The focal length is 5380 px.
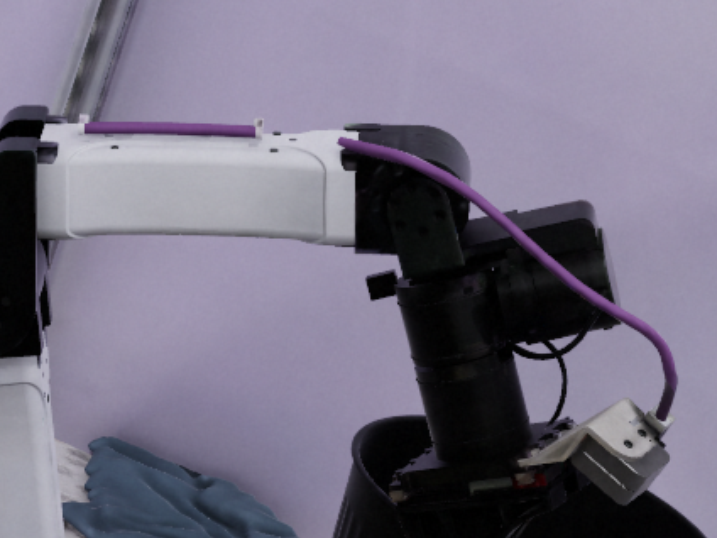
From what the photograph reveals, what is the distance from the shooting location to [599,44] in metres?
3.778

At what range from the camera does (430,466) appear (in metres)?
3.057

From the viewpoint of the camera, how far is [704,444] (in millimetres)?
3813

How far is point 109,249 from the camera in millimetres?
3924

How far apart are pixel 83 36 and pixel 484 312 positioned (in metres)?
0.891

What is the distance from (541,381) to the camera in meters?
3.841

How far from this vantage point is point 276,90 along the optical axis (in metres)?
3.859

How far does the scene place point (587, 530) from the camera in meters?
3.312

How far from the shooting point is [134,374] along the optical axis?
3938mm

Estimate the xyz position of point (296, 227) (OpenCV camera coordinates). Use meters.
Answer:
(-0.035, -0.023, 3.017)

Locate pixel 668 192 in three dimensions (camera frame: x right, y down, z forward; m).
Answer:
(0.218, -0.054, 3.784)

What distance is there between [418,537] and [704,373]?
2.447ft

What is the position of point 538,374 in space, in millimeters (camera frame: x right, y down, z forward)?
(129, 75, 3841)

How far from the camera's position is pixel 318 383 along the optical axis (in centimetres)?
389.4
